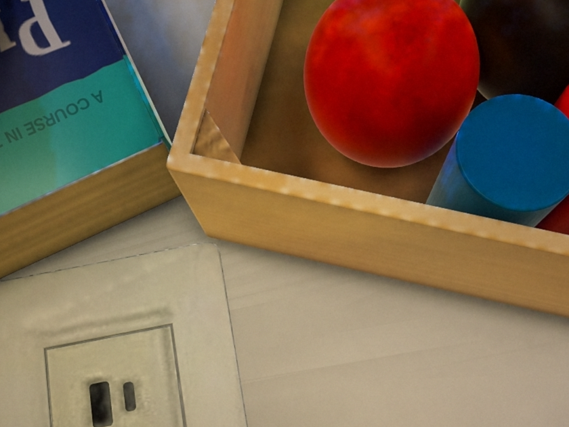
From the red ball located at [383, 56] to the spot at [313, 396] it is 0.101 m.
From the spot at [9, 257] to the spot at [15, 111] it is 0.046 m.
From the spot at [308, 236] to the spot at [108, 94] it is 0.067 m.
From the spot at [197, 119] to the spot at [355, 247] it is 0.057 m.
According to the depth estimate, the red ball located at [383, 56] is 0.178 m from the camera.
